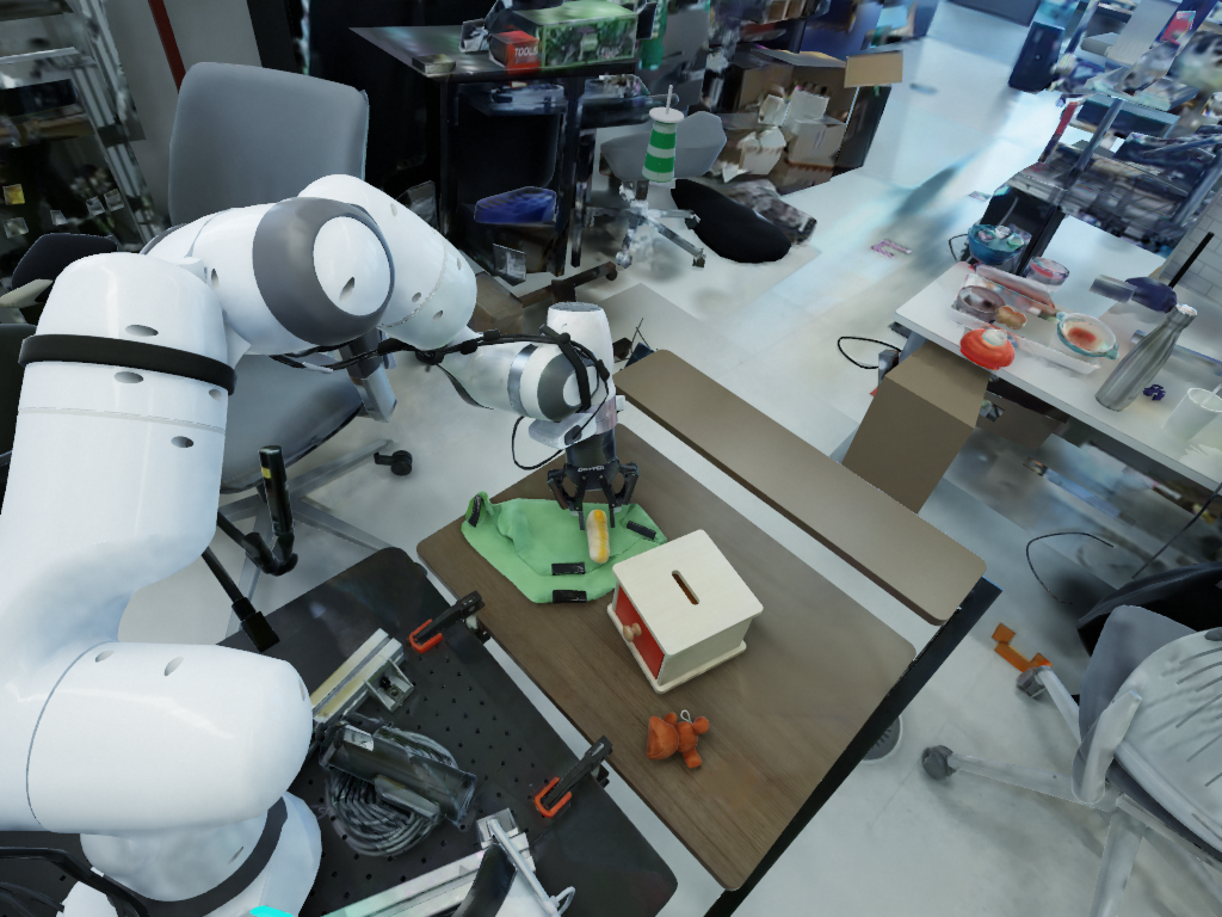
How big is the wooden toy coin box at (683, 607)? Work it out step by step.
True span ≈ 18.6 cm
Endpoints: (649, 550), (718, 664)
Span in pixels = √((718 - 649)² + (664 - 550)²) = 133 px
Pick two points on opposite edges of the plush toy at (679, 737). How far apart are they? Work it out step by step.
True span ≈ 6.5 cm
Endpoints: (648, 731), (698, 741)
Span in pixels = √((698 - 648)² + (741 - 731)²) = 51 px
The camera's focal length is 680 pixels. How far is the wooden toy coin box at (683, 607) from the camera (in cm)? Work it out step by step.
Distance from the camera = focal length × true span / span in pixels = 680 × 18.6 / 133 = 95.1 cm
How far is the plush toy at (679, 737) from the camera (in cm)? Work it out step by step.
Distance from the camera = focal length × true span / span in pixels = 680 × 6.5 / 51 = 86.7 cm
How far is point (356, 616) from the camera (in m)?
0.936
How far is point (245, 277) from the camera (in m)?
0.460
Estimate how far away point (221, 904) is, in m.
0.556
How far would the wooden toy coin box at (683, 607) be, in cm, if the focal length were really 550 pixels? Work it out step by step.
Distance from the camera = focal length × true span / span in pixels = 550 × 18.6 / 133 = 76.9 cm
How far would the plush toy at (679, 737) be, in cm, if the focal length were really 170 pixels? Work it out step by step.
Distance from the camera = focal length × true span / span in pixels = 170 × 6.5 / 51 = 21.7 cm
